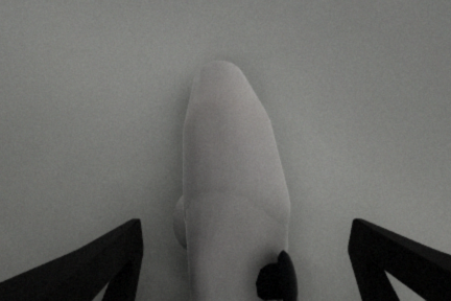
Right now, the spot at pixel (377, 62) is 127 millimeters from the gripper tips.
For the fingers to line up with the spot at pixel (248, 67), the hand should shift 6 millimeters to the right.
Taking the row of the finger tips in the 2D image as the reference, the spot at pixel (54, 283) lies below it.
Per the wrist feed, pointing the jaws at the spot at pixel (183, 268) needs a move down.
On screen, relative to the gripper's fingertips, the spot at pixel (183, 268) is lower.
